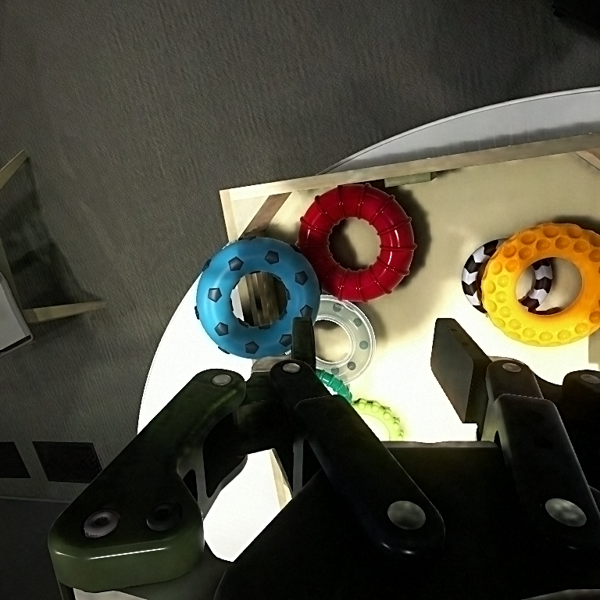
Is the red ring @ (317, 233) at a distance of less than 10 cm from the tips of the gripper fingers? Nope
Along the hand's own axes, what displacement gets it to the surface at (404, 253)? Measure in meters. Measured from the fingertips in the tool frame, the surface at (404, 253) lies 0.054 m to the right, 0.011 m down and 0.170 m forward.
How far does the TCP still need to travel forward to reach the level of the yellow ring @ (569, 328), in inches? That'd be 5.0 in.
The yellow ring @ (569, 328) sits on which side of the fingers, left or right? Right!
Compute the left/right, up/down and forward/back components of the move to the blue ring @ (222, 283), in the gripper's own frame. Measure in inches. It's 3.2 in to the left, 1.2 in down and 6.3 in forward in the gripper's frame.
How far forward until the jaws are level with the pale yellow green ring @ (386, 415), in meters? 0.178 m ahead.
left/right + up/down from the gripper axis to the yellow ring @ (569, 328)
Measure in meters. The sideways and vertical offset from the gripper's axis to the yellow ring @ (569, 328) is 0.161 m to the right and 0.053 m down.
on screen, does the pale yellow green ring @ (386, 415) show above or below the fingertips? The pale yellow green ring @ (386, 415) appears below the fingertips in the photo.
